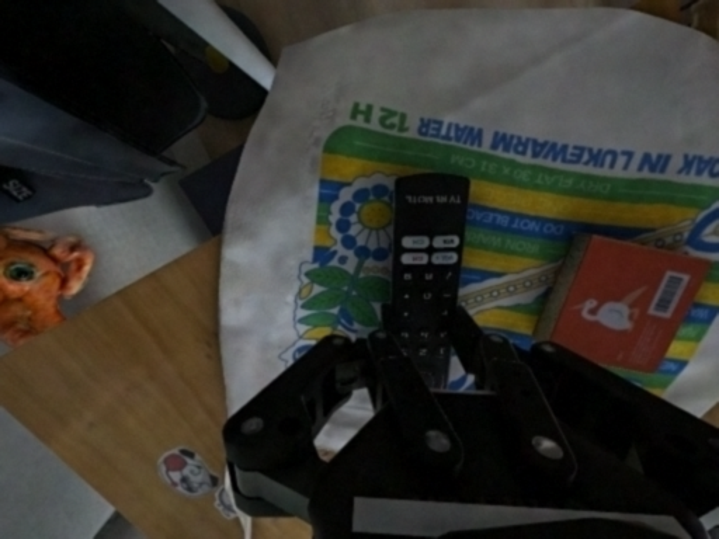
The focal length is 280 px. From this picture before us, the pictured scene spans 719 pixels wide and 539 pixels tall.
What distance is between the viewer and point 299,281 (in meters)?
0.17

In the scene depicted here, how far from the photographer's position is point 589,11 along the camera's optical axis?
130mm

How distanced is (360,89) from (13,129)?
209mm

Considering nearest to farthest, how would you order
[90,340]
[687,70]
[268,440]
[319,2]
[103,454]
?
[268,440]
[687,70]
[90,340]
[103,454]
[319,2]

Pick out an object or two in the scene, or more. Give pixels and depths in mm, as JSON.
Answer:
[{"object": "small red board book", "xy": [603, 291], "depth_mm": 156}]

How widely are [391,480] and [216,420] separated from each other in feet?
0.68

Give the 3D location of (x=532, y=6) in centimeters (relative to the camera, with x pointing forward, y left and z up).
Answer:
(89.0, -55.3, 83.9)

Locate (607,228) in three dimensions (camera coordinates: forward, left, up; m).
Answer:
(0.161, -0.143, 0.024)

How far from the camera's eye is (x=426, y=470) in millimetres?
63

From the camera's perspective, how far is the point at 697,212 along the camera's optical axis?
6.16 inches

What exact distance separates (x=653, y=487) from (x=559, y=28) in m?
0.18

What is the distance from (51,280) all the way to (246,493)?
888mm

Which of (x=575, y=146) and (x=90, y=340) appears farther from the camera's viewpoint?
(x=90, y=340)

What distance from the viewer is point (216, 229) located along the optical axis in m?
0.71

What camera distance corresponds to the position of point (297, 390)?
0.291ft

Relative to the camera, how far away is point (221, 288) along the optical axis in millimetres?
172

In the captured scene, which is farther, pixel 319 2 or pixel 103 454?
pixel 319 2

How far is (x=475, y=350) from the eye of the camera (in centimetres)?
12.9
